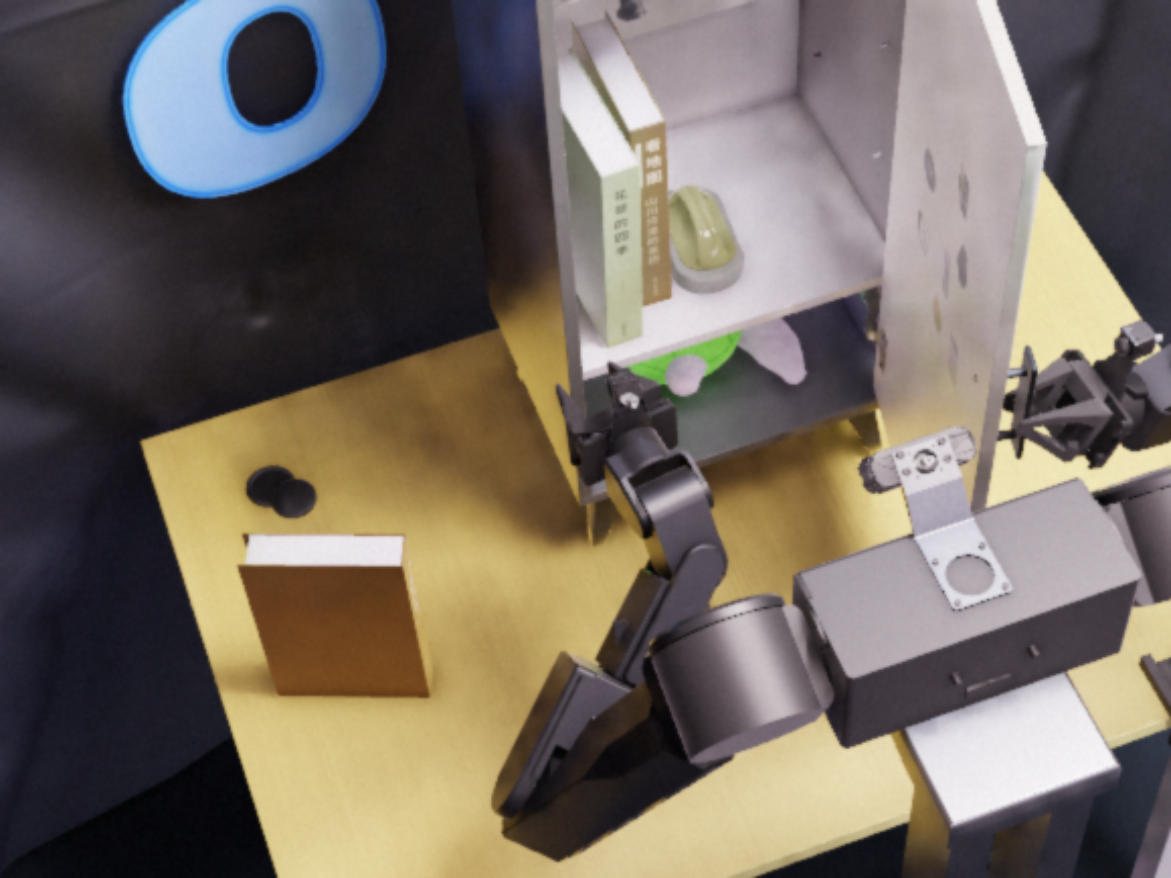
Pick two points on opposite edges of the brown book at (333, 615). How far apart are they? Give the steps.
True size ≈ 18.0 cm
Edges: (253, 615), (422, 615)
Size in pixels = 422 - 253 = 169 px
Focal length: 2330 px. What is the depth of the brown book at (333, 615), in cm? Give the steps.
Depth = focal length × true size / size in pixels = 2330 × 18.0 / 169 = 248.2 cm
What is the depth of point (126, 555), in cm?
302.7
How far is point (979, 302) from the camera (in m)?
2.05
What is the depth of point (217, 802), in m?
3.39
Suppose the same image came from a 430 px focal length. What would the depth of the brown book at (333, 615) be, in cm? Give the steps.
Depth = focal length × true size / size in pixels = 430 × 18.0 / 169 = 45.8 cm
